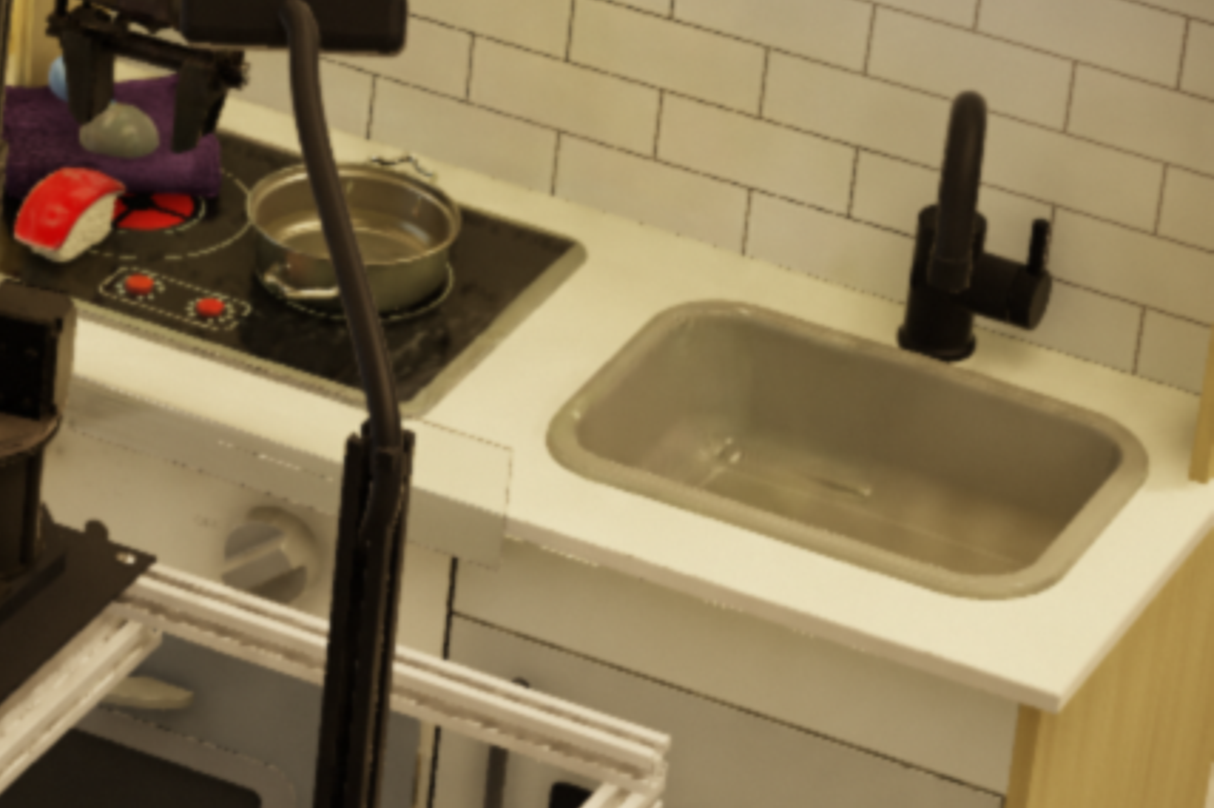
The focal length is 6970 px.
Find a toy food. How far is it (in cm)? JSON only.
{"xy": [86, 209], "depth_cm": 320.2}
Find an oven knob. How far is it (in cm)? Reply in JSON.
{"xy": [260, 564], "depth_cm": 311.0}
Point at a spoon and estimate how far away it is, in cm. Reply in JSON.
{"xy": [117, 132], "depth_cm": 327.4}
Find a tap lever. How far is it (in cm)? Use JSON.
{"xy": [1022, 303], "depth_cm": 316.6}
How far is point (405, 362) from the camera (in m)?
3.153
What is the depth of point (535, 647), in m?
3.084
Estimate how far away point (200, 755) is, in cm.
319.2
